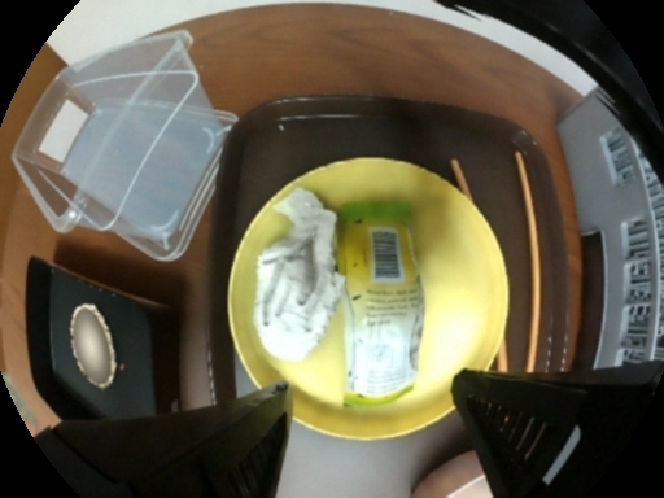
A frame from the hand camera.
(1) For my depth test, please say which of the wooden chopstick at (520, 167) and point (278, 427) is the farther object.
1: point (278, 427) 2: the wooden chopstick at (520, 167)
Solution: 2
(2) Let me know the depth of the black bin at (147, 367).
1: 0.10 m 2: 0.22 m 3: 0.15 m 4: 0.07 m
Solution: 3
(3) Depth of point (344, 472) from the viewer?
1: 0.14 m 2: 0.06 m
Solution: 1
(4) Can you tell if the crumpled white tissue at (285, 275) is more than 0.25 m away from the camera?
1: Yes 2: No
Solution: 2
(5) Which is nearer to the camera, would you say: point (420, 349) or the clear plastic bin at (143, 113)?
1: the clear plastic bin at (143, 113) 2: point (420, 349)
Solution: 1
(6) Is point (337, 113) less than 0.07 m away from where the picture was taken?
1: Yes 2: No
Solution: 2
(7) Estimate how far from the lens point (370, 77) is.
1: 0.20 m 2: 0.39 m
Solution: 1
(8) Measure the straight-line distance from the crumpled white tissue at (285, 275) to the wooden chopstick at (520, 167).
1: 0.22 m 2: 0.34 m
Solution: 1
